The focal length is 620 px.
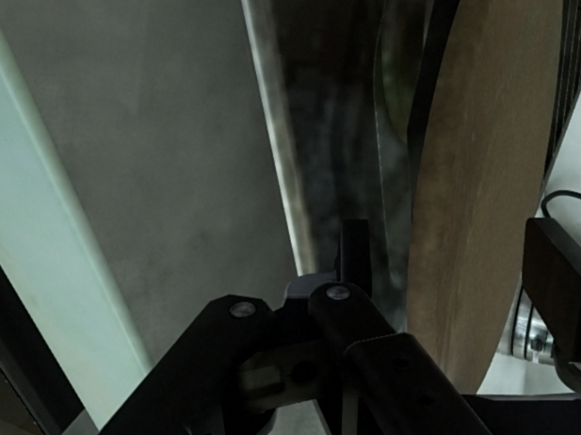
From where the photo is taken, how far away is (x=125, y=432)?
9.2 cm

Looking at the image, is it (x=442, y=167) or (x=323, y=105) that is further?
(x=323, y=105)

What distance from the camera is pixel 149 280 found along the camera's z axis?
0.486 ft

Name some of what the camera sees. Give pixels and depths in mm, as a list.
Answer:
- brown round board (469, 263): 193 mm

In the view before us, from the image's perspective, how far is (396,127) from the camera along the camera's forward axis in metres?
0.30

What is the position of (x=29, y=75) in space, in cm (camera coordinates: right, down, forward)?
(-4.5, -2.4, 11.1)

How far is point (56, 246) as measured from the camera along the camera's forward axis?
0.14 metres

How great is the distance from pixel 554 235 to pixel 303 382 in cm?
7.4

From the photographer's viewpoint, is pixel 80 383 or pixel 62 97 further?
pixel 80 383

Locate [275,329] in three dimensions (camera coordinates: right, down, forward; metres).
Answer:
(-0.003, 0.022, 0.124)

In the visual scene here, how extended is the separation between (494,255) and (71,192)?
0.16m

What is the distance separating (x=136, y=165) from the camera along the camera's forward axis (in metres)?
0.14

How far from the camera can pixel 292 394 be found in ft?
0.41

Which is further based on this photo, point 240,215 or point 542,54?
point 542,54

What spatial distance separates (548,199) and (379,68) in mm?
568

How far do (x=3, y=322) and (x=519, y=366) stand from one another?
2.726ft

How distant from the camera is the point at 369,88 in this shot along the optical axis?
224mm

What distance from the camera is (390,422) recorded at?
0.09 m
